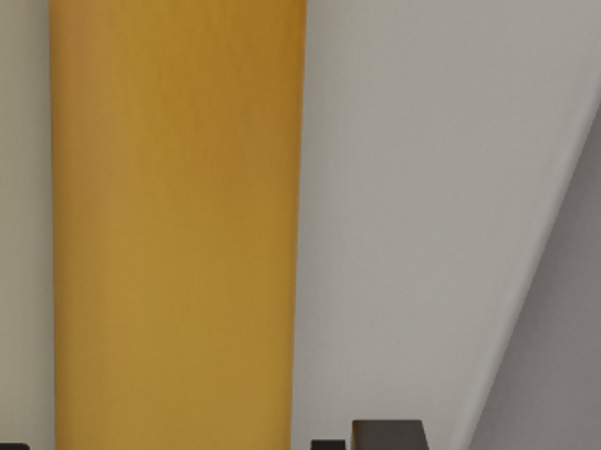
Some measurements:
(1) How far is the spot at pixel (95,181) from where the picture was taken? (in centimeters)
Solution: 12.7 cm
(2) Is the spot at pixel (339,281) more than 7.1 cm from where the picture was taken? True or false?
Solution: true
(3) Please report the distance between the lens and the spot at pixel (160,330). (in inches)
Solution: 4.9 in
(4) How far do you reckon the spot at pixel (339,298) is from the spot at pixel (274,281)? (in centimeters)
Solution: 3.8 cm
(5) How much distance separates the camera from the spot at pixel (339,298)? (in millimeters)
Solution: 164 mm
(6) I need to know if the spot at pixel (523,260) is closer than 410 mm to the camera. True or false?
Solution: true
